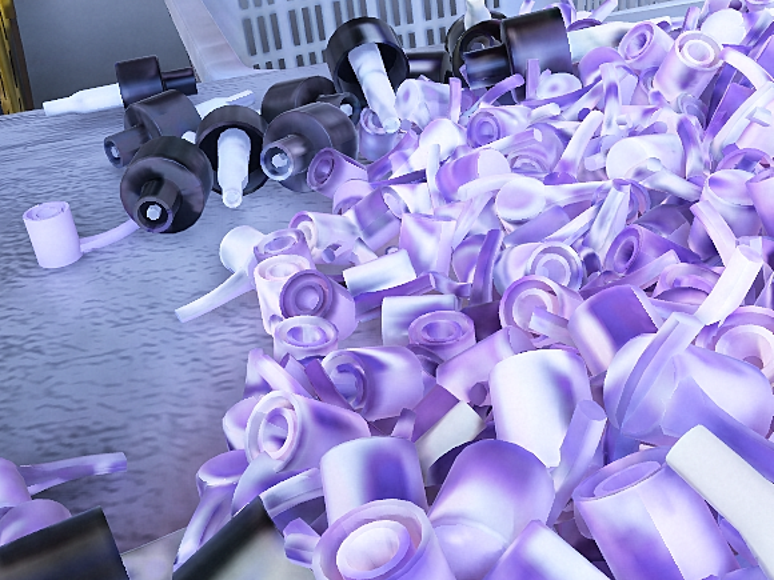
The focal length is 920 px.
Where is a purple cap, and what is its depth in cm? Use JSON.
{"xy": [701, 50], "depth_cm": 28.9}
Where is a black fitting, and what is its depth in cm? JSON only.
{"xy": [150, 75], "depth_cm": 43.2}
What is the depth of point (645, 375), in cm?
13.2
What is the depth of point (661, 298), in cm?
19.2
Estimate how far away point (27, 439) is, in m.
0.238
